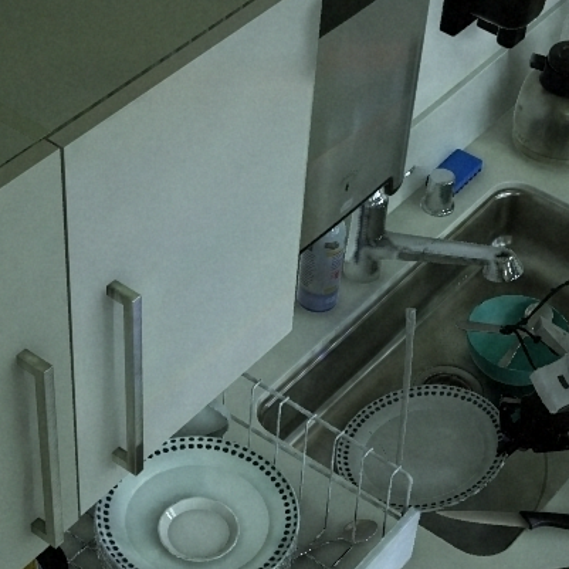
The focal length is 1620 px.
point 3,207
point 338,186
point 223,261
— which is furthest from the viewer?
point 338,186

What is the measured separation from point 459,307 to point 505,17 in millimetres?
506

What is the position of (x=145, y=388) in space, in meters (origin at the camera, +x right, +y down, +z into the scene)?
(-0.134, 0.100, 1.564)

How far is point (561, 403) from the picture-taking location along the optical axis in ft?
7.205

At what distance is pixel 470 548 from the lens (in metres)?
2.342

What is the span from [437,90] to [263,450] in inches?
27.99

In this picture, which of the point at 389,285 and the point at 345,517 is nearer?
the point at 345,517

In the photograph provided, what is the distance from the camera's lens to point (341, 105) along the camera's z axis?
1898 mm

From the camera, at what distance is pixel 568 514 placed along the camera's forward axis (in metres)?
2.201

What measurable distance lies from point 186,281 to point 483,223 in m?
1.284

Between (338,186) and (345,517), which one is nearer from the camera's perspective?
(338,186)

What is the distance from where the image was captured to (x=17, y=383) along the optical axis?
1.370 metres

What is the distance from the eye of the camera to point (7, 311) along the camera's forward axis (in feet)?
4.288

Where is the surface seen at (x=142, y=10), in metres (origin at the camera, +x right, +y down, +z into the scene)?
(-0.122, -0.236, 1.405)

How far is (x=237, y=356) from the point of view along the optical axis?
1.701 m

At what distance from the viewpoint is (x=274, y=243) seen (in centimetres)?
164.6

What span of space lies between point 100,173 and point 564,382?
1.062m
